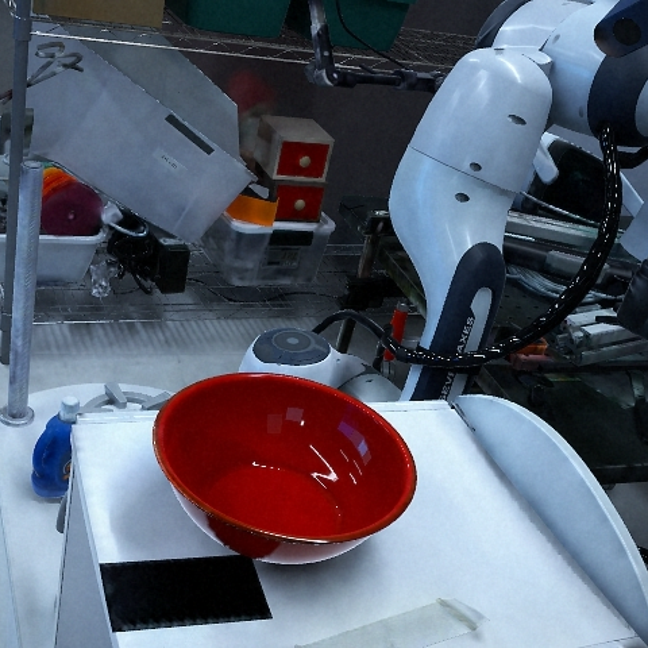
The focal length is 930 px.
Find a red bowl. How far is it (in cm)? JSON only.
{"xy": [270, 429], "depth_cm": 61.5}
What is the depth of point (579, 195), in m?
1.333
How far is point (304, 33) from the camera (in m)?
2.046
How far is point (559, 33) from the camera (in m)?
0.826
